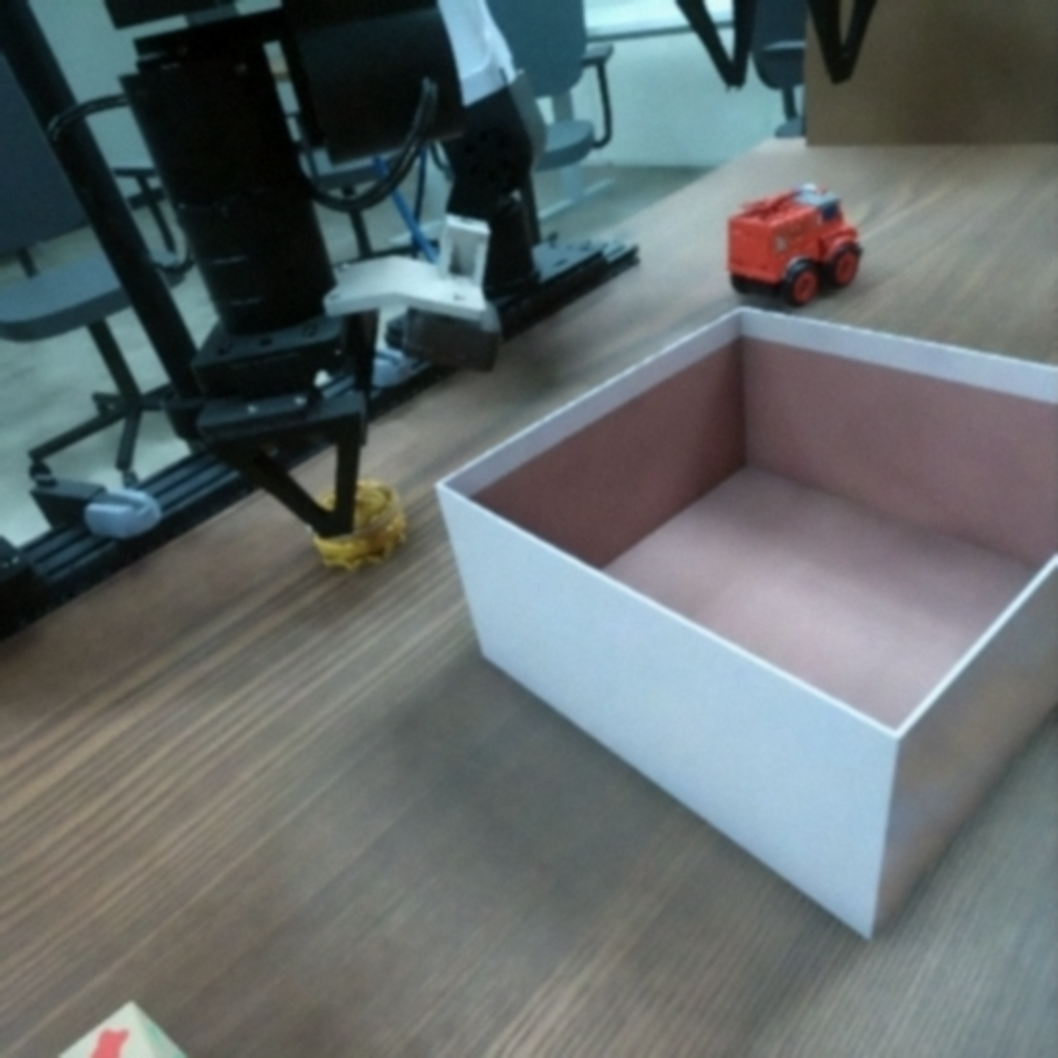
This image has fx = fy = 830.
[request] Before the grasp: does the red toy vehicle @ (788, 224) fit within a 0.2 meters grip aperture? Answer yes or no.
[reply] yes
